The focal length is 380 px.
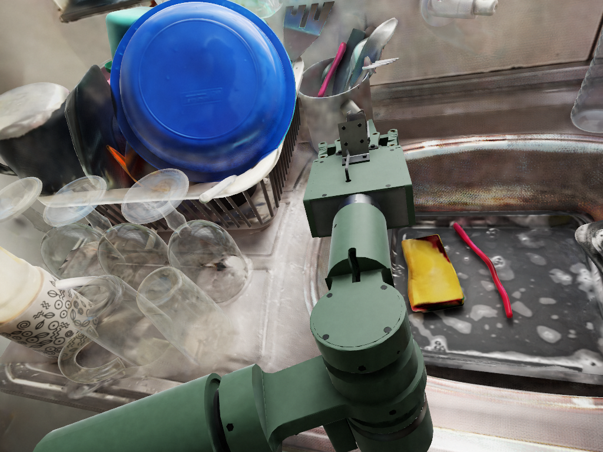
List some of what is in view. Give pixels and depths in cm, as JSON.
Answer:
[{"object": "slotted spatula", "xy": [295, 49], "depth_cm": 56.0}, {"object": "wavy red rod", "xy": [503, 293], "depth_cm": 47.9}, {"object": "blue plastic bowl", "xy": [169, 72], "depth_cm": 39.8}, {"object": "clear drinking glass", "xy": [227, 266], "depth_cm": 44.0}, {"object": "clear glass mug", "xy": [99, 300], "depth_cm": 39.3}]

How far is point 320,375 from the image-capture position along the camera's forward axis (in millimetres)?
241

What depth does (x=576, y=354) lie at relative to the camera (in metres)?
0.425

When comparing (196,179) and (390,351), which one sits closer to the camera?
(390,351)

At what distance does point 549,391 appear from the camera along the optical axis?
16.31 inches

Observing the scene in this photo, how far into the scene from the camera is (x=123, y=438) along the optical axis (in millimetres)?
217

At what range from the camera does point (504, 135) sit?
1.743 feet

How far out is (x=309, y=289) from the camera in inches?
18.13

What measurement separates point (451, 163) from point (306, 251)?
0.259 m

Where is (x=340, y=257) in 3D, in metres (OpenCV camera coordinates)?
(0.025, 0.020, 0.246)

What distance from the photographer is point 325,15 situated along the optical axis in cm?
54.4

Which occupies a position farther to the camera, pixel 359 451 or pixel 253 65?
pixel 253 65

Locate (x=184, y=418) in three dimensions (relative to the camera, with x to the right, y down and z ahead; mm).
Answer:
(-67, 109, 216)

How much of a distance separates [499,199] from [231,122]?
0.417 metres

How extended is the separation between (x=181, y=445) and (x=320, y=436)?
17.4cm

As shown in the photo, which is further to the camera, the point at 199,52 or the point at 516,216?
the point at 516,216

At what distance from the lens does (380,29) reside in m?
0.502

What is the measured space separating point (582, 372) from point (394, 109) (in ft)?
1.413
